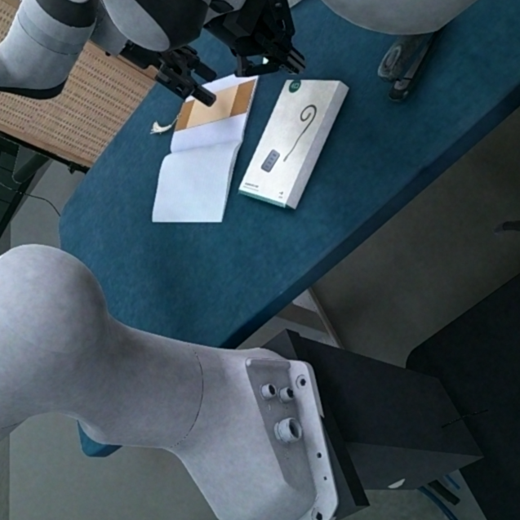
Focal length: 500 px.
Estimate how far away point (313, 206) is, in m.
0.68
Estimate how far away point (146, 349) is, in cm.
46.5
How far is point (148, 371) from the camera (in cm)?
45.2
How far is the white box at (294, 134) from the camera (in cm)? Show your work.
True size ≈ 19.2 cm
Edge pixels: (266, 201), (319, 80)
Apparent size = √((319 - 266)² + (201 - 80)²) = 132 px
Distance from the camera = focal length × true size / apparent size = 500 × 19.2 / 132 = 72.7 cm
